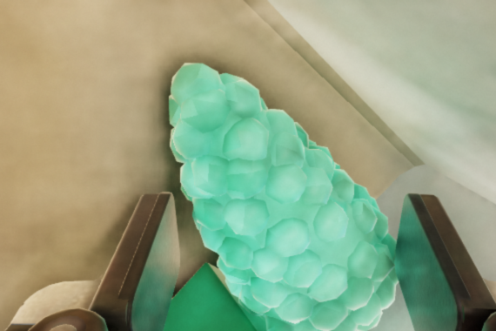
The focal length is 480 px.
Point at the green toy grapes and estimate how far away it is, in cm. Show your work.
Pixel: (326, 239)
Edges: (168, 105), (377, 323)
Size in pixels = √((377 − 168)² + (323 − 105)²) = 302 px
Physical size ≈ 6.7 cm
Depth = focal length × physical size / size in pixels = 480 × 6.7 / 302 = 10.6 cm
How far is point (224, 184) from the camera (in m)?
0.093
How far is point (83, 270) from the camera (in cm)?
11.4
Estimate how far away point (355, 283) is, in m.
0.104
